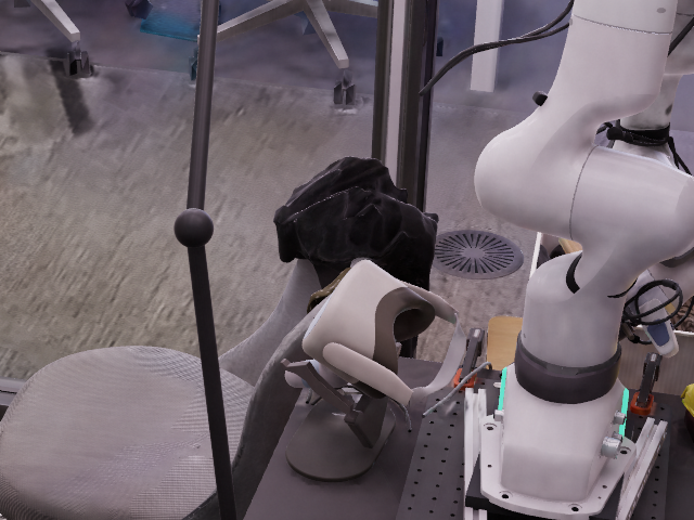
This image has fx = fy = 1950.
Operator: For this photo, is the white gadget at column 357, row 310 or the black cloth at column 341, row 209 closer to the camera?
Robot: the white gadget
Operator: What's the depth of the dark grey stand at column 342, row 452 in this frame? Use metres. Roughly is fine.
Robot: approximately 2.3 m
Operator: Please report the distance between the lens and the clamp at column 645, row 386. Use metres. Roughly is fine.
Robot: approximately 2.5 m
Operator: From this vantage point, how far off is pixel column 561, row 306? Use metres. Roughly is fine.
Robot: approximately 2.2 m
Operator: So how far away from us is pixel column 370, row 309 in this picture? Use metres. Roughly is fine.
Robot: approximately 2.2 m
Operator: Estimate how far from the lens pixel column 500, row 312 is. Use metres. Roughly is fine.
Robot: approximately 4.2 m
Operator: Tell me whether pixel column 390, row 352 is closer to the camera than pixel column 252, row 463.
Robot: yes
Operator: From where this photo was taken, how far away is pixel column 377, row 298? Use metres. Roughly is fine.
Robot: approximately 2.3 m
